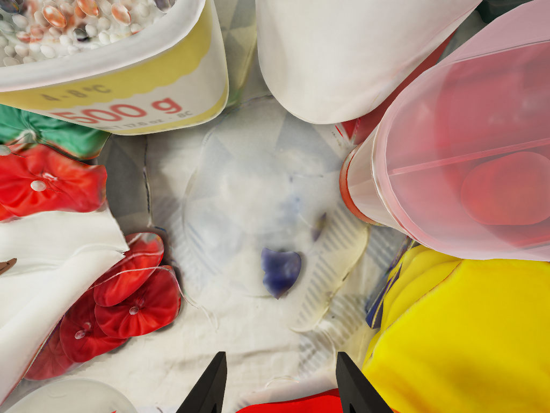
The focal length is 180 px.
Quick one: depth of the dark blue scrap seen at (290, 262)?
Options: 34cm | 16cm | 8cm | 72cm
16cm
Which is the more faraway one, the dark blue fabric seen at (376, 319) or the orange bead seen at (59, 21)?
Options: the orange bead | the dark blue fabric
the dark blue fabric
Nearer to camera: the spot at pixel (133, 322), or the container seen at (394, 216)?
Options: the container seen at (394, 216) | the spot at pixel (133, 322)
the container seen at (394, 216)
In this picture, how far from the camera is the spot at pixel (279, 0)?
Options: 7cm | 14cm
7cm
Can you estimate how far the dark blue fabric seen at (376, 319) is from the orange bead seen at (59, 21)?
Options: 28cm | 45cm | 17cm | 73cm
28cm
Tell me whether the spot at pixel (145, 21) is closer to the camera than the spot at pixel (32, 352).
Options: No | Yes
Yes
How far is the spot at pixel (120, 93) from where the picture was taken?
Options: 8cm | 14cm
8cm
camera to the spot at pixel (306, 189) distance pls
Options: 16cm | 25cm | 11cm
16cm
